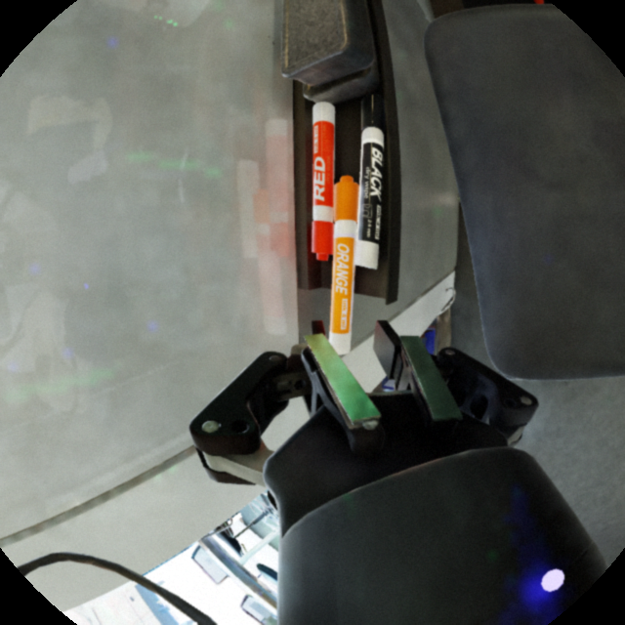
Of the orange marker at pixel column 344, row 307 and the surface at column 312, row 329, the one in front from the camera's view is the surface at column 312, row 329.
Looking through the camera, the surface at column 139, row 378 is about 123 millimeters away.
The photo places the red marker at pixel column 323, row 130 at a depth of 160 millimeters.
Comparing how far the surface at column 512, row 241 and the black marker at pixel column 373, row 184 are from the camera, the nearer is the black marker at pixel column 373, row 184.
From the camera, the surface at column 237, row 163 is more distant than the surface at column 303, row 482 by 86 millimeters.
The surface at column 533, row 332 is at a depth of 225 millimeters.
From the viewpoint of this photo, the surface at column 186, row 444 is 153 millimeters away.
